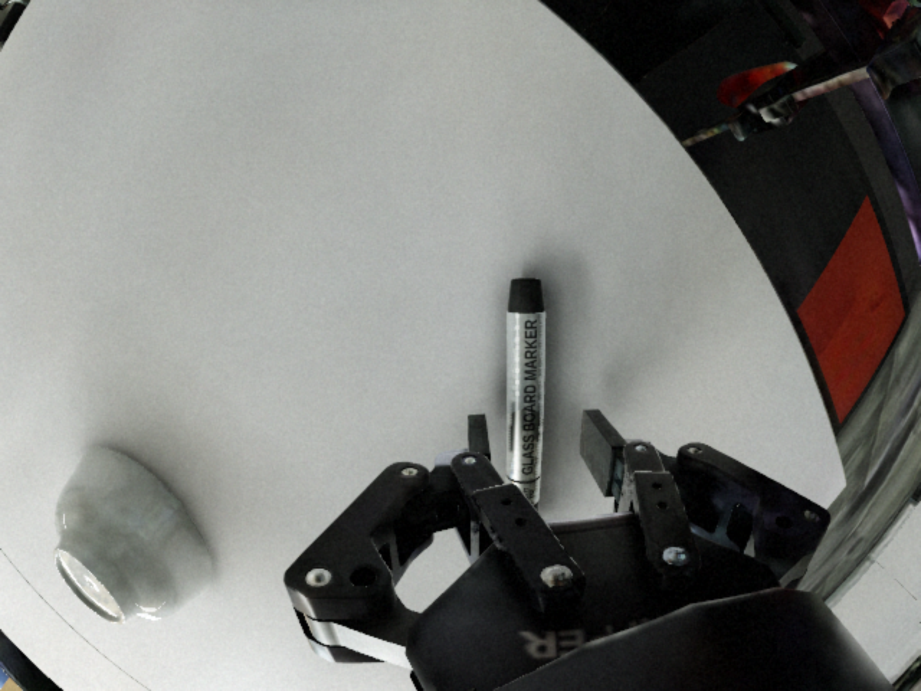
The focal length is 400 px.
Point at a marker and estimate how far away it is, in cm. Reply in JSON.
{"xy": [520, 379], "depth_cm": 15.3}
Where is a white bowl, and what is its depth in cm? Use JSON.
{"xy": [102, 542], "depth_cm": 13.6}
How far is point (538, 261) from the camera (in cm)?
15.8
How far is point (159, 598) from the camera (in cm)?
15.1
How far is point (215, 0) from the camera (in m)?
0.120
